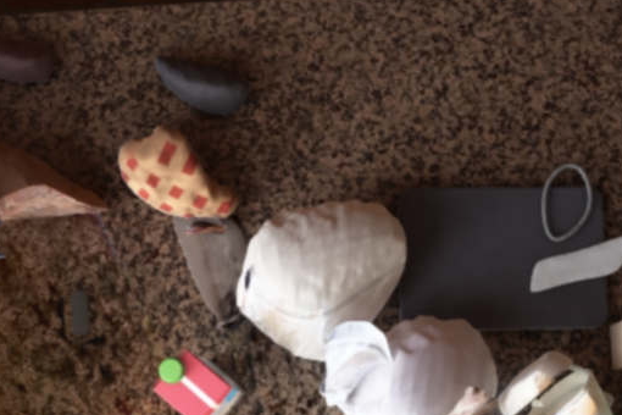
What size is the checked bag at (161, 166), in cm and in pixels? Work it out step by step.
Real size: about 16.3 cm
Opposite edges: (135, 138), (207, 217)
Size in the image = sqrt((207 - 135)^2 + (217 - 138)^2) = 107 px
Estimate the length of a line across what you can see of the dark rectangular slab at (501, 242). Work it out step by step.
Real size: about 23.0 cm
Opposite edges: (500, 187), (504, 329)
Size in the image = sqrt((504 - 500)^2 + (329 - 187)^2) = 142 px
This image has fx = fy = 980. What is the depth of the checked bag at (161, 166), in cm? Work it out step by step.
Depth = focal length * real size / size in the image = 980 * 16.3 / 107 = 149.3 cm
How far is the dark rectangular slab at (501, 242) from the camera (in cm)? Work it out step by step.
Depth = focal length * real size / size in the image = 980 * 23.0 / 142 = 158.7 cm
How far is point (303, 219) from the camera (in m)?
1.442
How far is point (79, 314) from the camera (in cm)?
155.2
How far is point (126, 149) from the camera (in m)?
1.518
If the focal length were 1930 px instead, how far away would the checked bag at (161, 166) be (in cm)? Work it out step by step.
Depth = focal length * real size / size in the image = 1930 * 16.3 / 107 = 294.0 cm
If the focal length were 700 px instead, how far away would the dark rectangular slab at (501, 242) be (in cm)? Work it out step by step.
Depth = focal length * real size / size in the image = 700 * 23.0 / 142 = 113.4 cm
